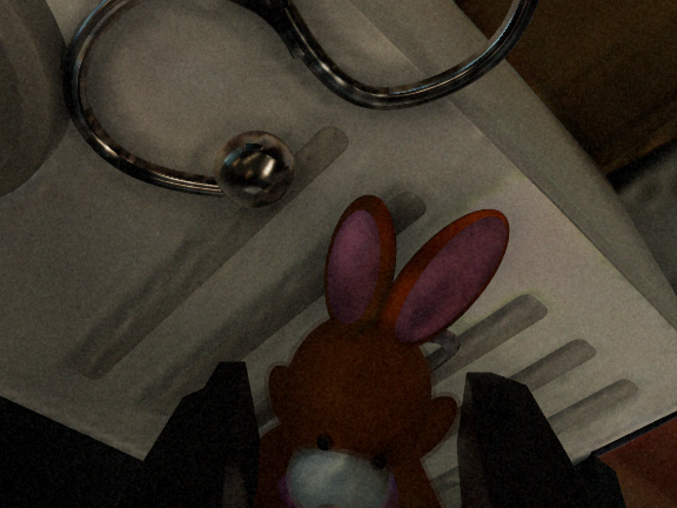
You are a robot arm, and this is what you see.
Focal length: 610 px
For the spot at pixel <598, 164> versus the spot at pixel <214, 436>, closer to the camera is the spot at pixel <214, 436>.
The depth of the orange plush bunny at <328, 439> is 100 millimeters.
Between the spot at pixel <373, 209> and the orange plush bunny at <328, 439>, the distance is 38 millimeters.
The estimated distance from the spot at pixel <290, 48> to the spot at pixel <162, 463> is 64 millimeters.
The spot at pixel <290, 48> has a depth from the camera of 87 millimeters.
